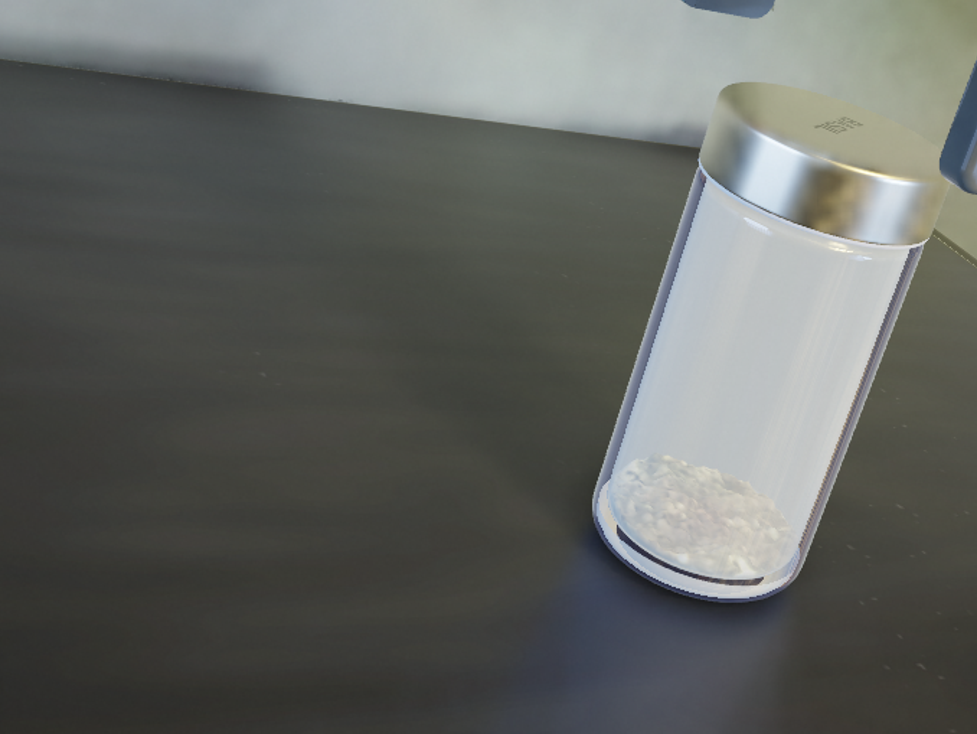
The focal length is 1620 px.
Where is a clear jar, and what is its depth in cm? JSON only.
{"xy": [777, 300], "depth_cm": 28.0}
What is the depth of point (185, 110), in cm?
46.1
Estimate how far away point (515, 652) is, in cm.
27.5
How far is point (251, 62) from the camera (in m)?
0.49
